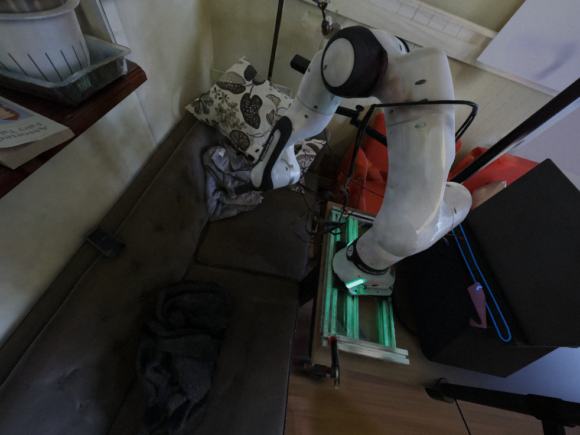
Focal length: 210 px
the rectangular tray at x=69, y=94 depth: 488 mm
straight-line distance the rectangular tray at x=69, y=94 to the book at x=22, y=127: 126 mm
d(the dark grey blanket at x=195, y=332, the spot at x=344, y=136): 1527 mm
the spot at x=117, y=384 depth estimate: 685 mm
